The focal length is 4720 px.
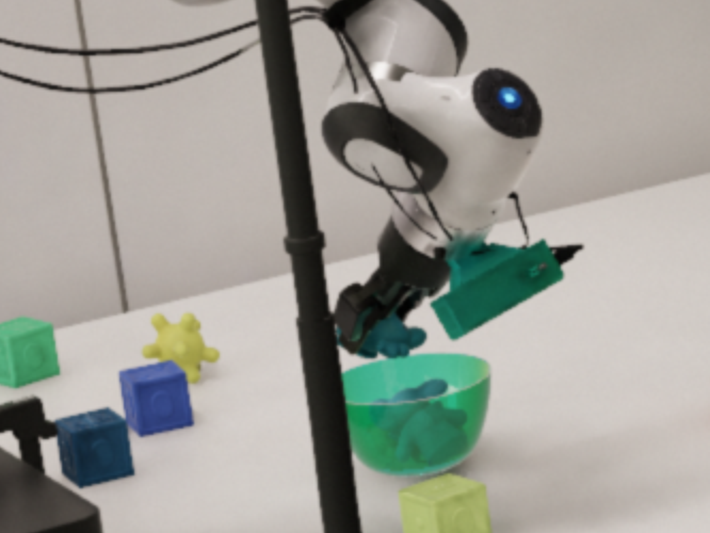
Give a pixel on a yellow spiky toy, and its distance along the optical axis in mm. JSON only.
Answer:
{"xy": [184, 346], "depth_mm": 4561}

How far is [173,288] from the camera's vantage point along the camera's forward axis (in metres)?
4.903

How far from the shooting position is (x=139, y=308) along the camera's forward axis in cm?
489.2

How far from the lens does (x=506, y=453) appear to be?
4226mm

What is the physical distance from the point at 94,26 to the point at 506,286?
87.3 centimetres

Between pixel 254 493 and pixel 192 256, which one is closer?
pixel 254 493

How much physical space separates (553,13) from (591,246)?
280mm

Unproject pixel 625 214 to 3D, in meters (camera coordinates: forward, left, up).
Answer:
(4.995, -0.287, 0.055)

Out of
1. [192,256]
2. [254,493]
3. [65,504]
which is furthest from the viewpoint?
[192,256]

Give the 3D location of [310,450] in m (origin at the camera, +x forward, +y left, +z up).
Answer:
(4.316, 0.041, -0.169)

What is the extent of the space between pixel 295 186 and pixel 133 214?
126.1 cm

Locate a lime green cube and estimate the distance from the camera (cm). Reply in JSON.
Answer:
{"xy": [459, 527], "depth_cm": 395.5}

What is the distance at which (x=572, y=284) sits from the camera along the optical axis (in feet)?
15.584

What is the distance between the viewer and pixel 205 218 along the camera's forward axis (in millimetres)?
4902

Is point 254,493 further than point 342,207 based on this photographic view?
No

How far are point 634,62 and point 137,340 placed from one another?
662 millimetres

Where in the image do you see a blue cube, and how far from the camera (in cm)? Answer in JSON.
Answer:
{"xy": [163, 412], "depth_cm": 443.2}

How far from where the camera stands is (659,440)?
4199mm

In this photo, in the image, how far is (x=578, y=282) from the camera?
15.599 feet

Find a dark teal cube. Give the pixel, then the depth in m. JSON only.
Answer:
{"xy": [99, 442], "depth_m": 4.296}

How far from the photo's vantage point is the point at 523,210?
5.043m
